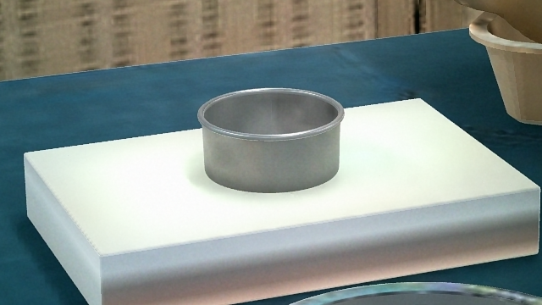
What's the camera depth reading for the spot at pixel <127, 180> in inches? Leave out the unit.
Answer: 28.7
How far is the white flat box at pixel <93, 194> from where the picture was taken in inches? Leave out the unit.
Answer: 28.2
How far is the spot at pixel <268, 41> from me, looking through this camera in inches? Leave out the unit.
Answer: 57.5
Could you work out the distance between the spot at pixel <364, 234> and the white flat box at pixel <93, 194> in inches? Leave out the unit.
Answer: 3.7
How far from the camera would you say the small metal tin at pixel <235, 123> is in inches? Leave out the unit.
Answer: 29.6
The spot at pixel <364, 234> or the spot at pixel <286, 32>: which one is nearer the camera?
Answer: spot at pixel <364, 234>
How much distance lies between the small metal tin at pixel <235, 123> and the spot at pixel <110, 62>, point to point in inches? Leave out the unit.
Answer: 27.8
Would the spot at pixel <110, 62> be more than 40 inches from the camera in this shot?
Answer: yes
